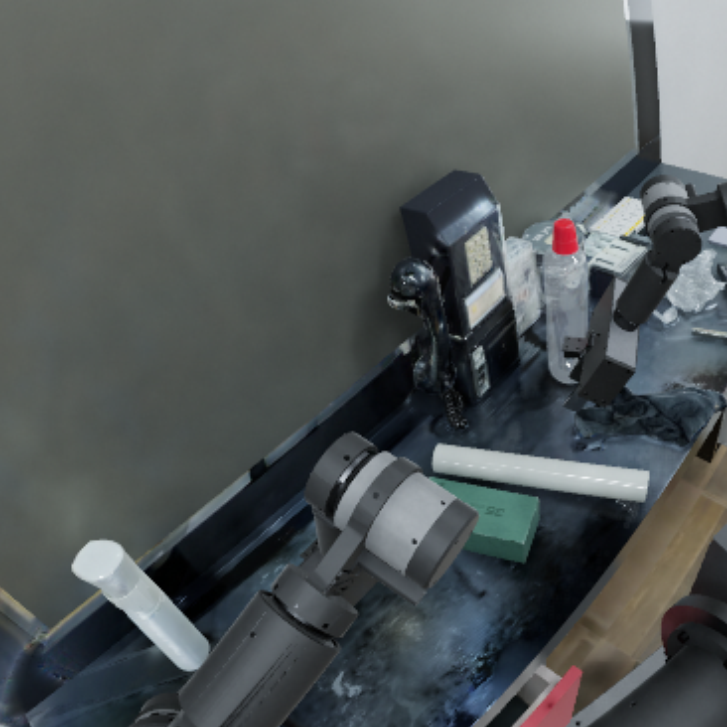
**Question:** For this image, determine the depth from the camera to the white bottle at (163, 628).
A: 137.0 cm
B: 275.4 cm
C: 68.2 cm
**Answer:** C

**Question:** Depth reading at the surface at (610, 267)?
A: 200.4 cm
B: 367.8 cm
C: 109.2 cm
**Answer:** C

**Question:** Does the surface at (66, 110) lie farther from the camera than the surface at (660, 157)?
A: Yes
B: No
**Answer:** B

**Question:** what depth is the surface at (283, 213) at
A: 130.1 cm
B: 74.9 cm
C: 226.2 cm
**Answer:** B

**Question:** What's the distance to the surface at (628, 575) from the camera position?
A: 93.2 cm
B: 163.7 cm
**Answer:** B

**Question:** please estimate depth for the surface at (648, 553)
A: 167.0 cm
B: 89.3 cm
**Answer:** A

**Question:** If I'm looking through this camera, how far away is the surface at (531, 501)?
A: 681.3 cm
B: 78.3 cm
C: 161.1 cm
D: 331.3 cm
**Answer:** B

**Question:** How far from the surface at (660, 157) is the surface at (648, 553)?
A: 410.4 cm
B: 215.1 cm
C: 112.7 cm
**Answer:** C

